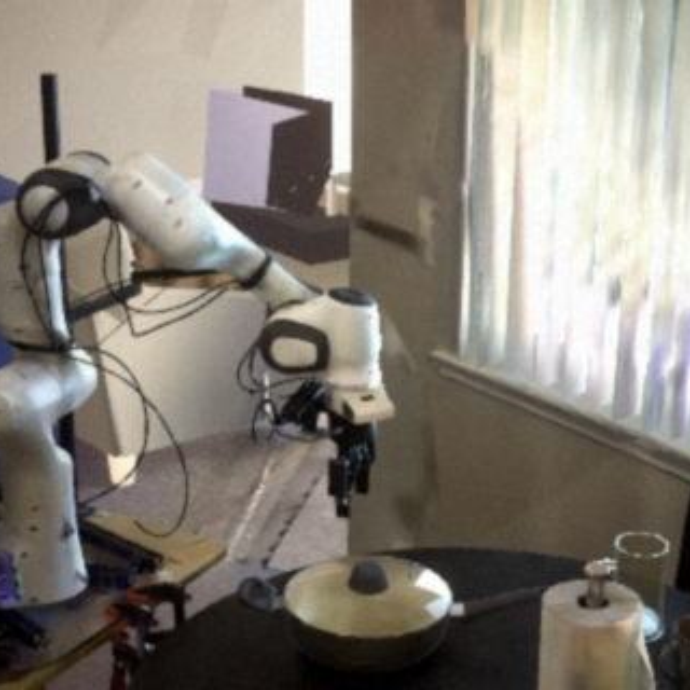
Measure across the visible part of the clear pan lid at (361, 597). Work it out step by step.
Actual size ~ 26.9 cm
Endpoints: (282, 597), (452, 597)
Size in the image = 452 - 282 = 170 px
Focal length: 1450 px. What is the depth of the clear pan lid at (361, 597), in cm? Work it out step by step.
Distance = focal length * actual size / size in the image = 1450 * 26.9 / 170 = 229.4 cm
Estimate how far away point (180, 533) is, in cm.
264.8
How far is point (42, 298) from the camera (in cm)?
217.0
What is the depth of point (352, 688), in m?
2.180
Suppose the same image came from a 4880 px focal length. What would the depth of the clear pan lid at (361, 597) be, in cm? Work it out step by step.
Distance = focal length * actual size / size in the image = 4880 * 26.9 / 170 = 772.2 cm
